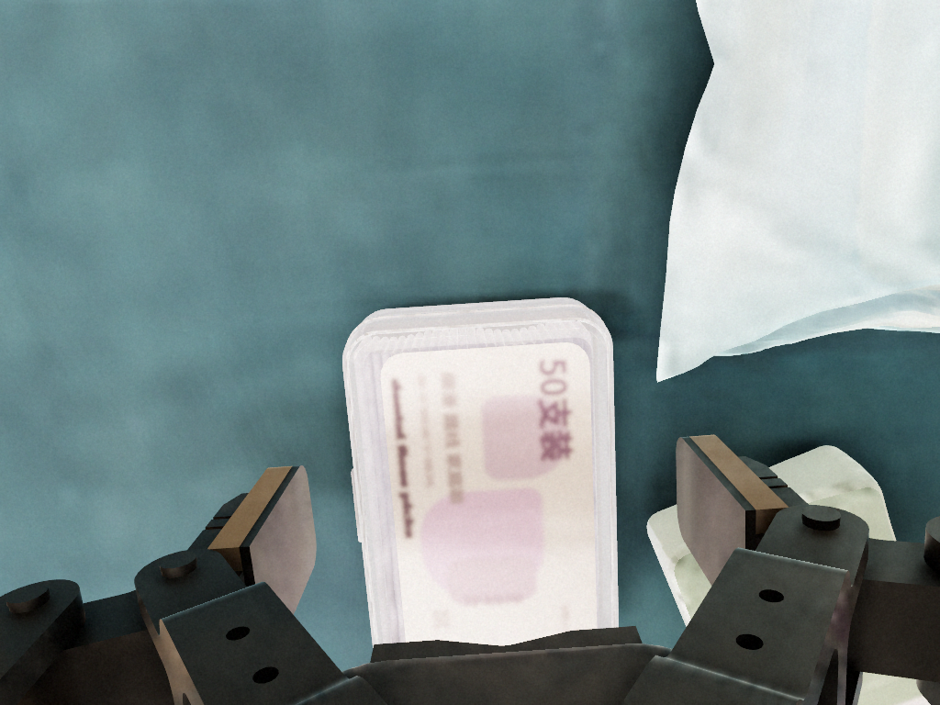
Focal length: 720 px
Tell me whether point x=565, y=19 is left or right of the end effector.
Answer:
Right
In the wrist camera image, what side-to-side and up-down translation aligns the tool tip with point x=98, y=194 (centimetres)? Spell it out.
Answer:
Left by nine centimetres / up by six centimetres
You're looking through the wrist camera. How would you move to aim straight at point x=330, y=375 (centimetres)? Spell it out.
Answer:
Left by four centimetres / up by two centimetres
Relative to the claw's center line in the wrist camera, how far up or down is point x=565, y=19 (centimetres)? Spell it out.
Answer:
Up by ten centimetres
How much more forward travel do the fingers need to be level with point x=98, y=194 (centimetres)? Spell it out.
Answer:
Three centimetres
